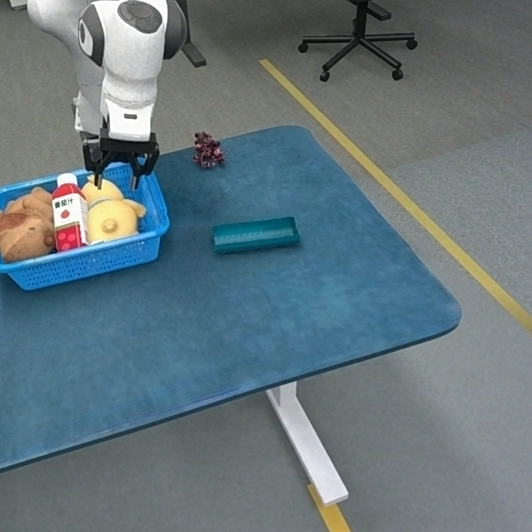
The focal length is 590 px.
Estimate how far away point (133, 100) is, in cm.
91.8
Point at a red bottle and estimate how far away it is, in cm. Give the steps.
Location: (70, 216)
Edge pixels: (53, 219), (87, 215)
Apparent span = √((87 - 53)² + (219 - 215)²) = 34 px
Physical span ≈ 6.6 cm
Depth = focal length × physical span / apparent span = 590 × 6.6 / 34 = 114.5 cm
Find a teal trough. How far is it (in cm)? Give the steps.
Location: (252, 232)
Edge pixels: (212, 239), (298, 229)
Apparent span = √((298 - 212)² + (239 - 229)²) = 87 px
Physical span ≈ 17.5 cm
Depth = focal length × physical span / apparent span = 590 × 17.5 / 87 = 118.7 cm
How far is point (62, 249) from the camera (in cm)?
111.8
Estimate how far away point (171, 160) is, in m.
1.456
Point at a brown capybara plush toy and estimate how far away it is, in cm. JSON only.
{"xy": [30, 228], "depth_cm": 108.3}
